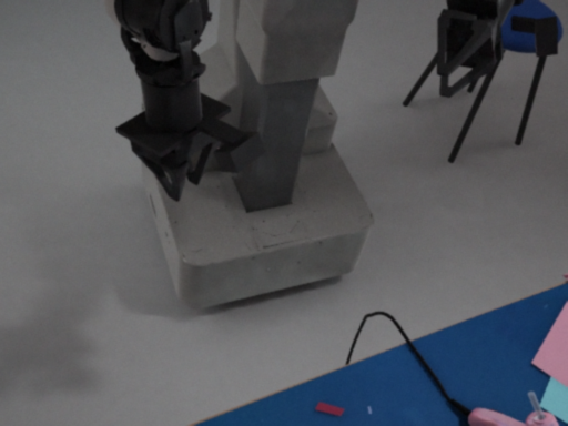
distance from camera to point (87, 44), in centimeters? 225 cm
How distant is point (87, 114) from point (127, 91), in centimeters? 17 cm
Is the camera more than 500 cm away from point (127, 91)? no
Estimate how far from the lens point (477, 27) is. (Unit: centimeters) 75 cm
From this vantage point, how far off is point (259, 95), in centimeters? 128 cm
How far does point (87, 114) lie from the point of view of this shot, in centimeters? 203 cm
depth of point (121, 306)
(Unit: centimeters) 160 cm
